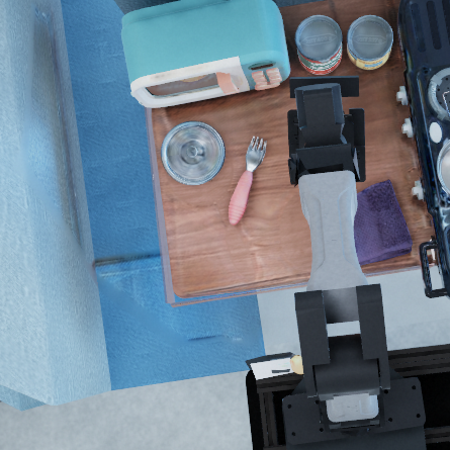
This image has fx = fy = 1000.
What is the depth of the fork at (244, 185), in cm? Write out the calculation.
Physical size ≈ 11.8 cm
Opposite edges: (231, 224), (257, 149)
Size in the image = √((257 − 231)² + (224 − 149)²) = 79 px
Depth = focal length × physical size / size in the image = 1000 × 11.8 / 79 = 149.4 cm
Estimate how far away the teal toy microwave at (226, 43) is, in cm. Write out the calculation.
Physical size ≈ 22.1 cm
Opposite edges: (125, 61), (284, 34)
Size in the image = √((284 − 125)² + (61 − 34)²) = 161 px
Depth = focal length × physical size / size in the image = 1000 × 22.1 / 161 = 137.3 cm
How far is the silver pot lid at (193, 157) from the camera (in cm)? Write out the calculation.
Physical size ≈ 9.7 cm
Opposite edges: (193, 120), (193, 185)
Size in the image = 185 − 120 = 65 px
Depth = focal length × physical size / size in the image = 1000 × 9.7 / 65 = 149.2 cm
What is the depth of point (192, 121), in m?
1.492
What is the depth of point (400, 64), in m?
1.494
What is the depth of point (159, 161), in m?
1.492
